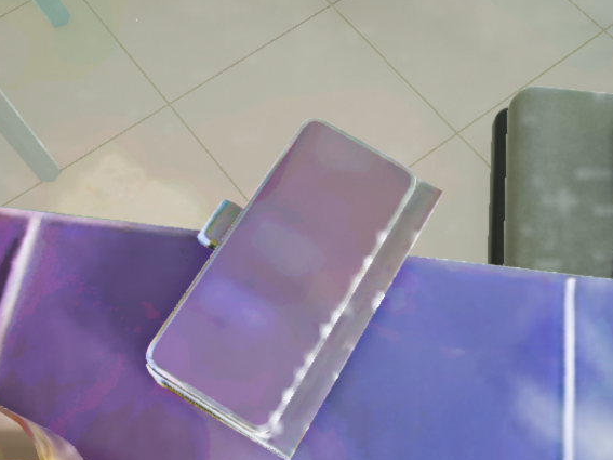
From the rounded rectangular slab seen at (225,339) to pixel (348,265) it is 7 centimeters.
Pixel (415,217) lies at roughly 40 centimeters from the camera.
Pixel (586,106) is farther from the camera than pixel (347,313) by 70 centimeters.
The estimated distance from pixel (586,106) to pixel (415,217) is 79 centimeters.
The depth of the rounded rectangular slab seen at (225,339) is 35 centimeters.
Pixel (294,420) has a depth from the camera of 35 centimeters.
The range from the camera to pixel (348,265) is 37 centimeters.
